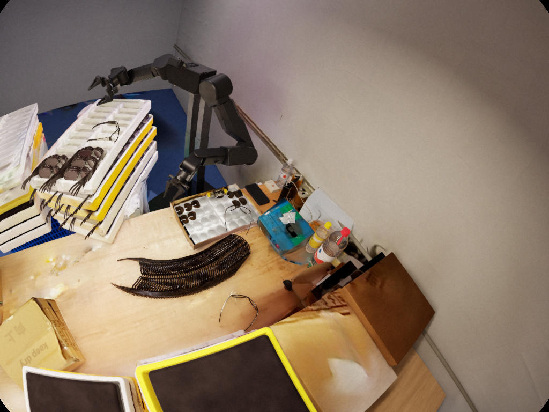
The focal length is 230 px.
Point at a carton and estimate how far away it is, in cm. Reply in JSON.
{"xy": [383, 278], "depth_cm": 82.6}
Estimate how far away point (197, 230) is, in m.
1.105
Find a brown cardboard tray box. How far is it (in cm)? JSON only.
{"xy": [173, 203], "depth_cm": 115.1}
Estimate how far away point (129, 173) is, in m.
0.989
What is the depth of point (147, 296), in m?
0.815
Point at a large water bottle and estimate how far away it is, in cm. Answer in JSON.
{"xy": [328, 249], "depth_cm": 104.1}
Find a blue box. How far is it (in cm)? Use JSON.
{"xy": [278, 230], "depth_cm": 114.9}
